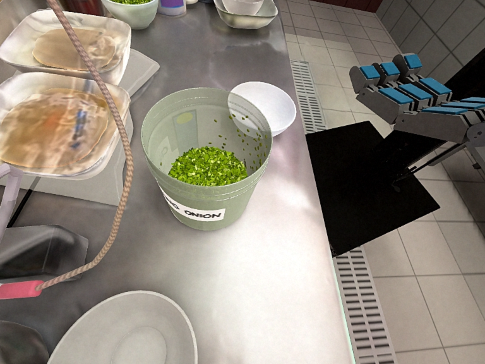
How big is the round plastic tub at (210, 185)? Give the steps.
Actual size: about 14.1 cm
Edge pixels: (178, 90), (244, 211)
Size in pixels = sqrt((244 - 178)^2 + (211 - 90)^2) = 138 px
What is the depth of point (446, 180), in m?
1.51
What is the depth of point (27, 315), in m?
0.20
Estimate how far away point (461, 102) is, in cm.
22.7
